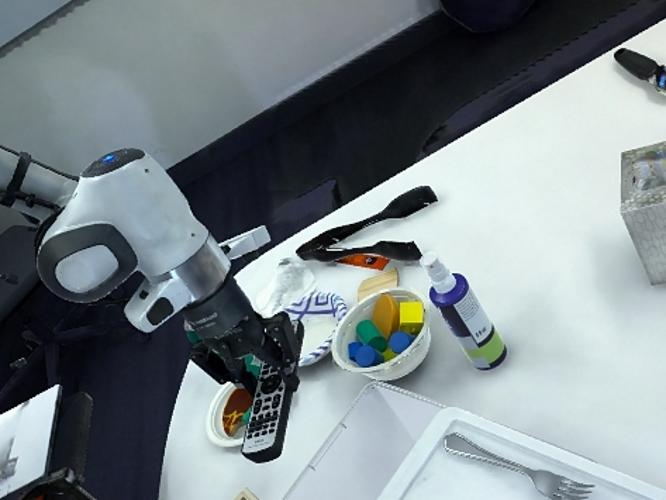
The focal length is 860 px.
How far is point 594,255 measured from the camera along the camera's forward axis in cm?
117.6

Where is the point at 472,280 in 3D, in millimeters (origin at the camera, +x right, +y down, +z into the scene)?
(204, 46, 1264)

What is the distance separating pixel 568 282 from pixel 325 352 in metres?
0.369

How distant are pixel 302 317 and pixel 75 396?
0.369m

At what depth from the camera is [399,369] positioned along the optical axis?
1.165 m

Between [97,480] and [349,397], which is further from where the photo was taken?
[97,480]

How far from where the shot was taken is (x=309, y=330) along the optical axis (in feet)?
4.493

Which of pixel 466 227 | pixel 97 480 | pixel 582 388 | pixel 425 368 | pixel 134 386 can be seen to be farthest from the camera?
pixel 134 386

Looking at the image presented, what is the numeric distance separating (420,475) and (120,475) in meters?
1.903

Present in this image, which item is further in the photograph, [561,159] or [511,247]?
[561,159]

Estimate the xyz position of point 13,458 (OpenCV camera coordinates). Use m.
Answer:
(-0.467, 0.305, 1.249)

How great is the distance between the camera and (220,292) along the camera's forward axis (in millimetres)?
973

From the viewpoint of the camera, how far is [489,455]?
86.1 cm

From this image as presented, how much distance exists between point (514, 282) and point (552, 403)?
229 mm

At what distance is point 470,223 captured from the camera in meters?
1.362

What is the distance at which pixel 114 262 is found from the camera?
91.9cm

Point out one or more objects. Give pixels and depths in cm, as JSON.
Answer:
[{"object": "remote", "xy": [265, 445], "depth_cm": 98.9}]

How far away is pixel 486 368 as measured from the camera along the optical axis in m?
1.118
